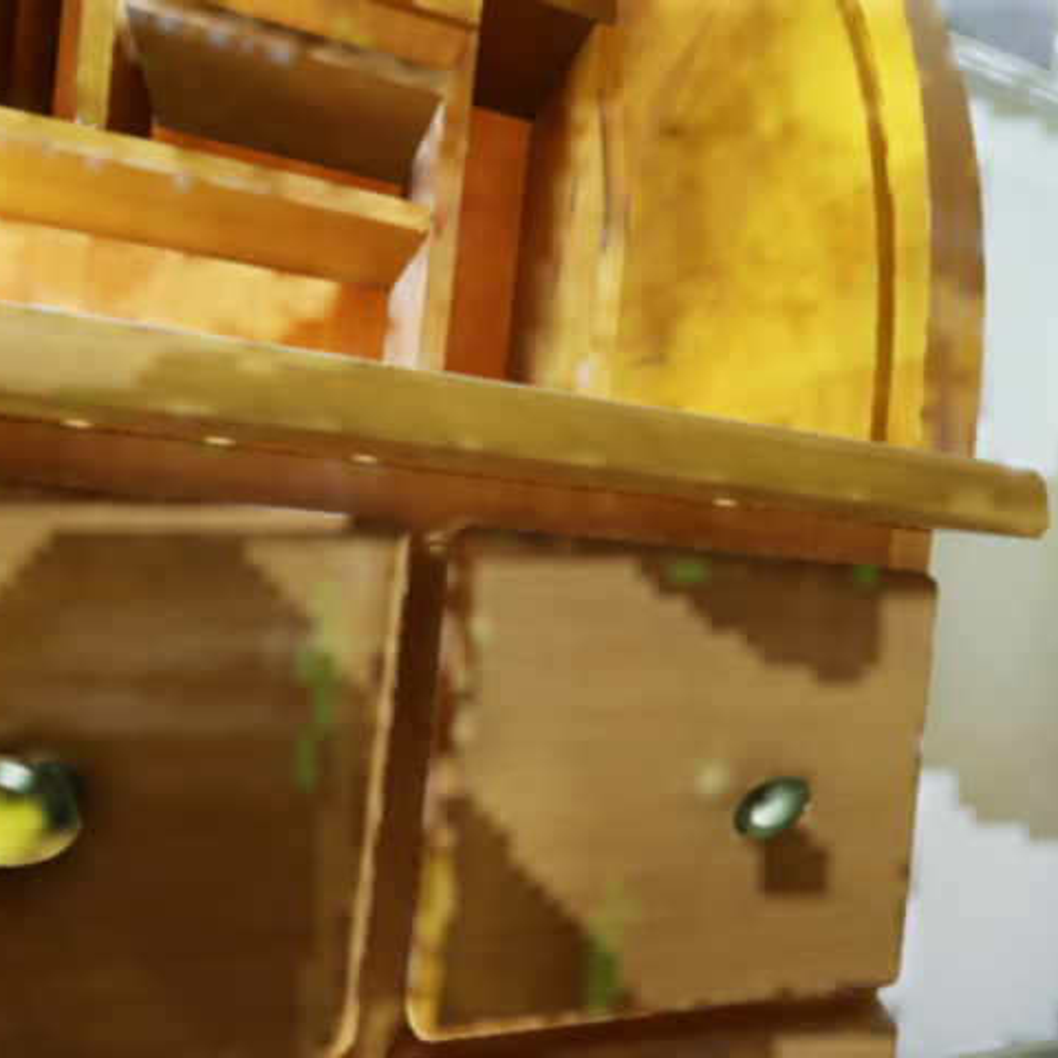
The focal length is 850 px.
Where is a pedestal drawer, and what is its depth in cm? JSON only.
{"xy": [598, 768], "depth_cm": 24.3}
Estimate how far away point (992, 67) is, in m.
0.99
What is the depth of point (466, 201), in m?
0.76
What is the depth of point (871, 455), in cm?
25.7
